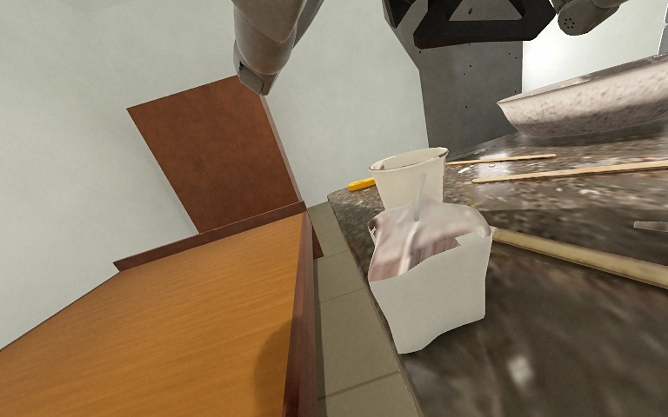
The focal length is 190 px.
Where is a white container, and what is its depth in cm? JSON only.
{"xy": [436, 251], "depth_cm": 5.9}
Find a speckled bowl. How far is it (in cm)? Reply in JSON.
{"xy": [600, 93], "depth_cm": 19.1}
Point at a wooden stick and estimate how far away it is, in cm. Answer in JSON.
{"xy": [646, 165], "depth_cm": 13.0}
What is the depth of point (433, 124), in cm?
61.1
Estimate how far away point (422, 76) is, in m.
0.592
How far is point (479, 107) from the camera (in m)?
0.506
